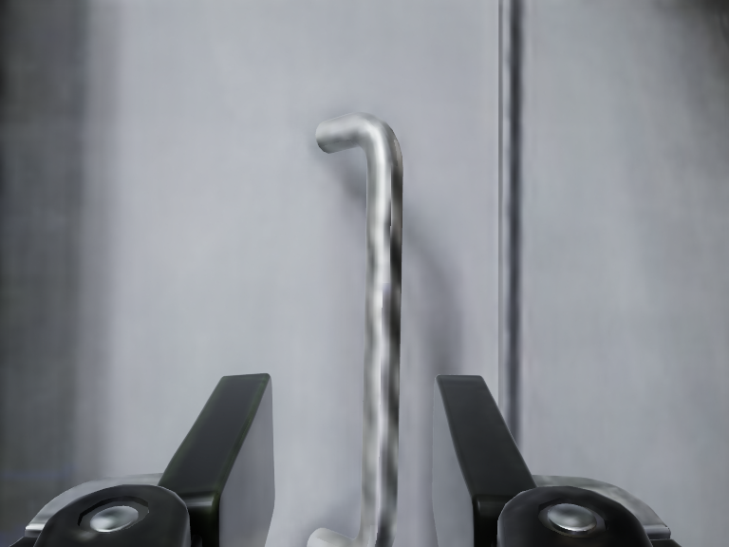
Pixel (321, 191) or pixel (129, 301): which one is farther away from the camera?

pixel (321, 191)

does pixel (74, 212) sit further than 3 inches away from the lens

Yep

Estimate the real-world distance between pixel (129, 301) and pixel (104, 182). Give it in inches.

1.0

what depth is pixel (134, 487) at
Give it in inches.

2.5

